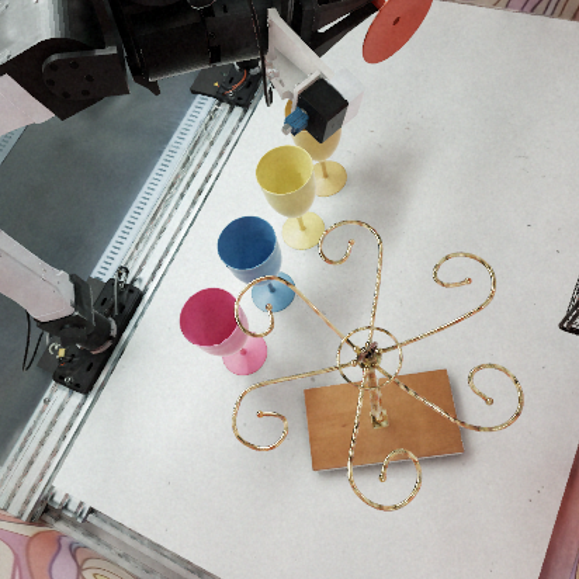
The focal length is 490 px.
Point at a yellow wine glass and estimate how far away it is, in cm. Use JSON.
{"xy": [276, 166], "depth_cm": 72.8}
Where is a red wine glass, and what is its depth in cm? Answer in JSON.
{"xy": [385, 41], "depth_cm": 42.1}
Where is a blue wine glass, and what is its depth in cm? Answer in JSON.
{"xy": [257, 250], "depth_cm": 73.6}
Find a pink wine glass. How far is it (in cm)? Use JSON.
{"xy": [205, 328], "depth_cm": 70.1}
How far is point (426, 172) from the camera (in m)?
0.83
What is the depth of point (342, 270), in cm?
80.3
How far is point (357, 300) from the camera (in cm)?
78.3
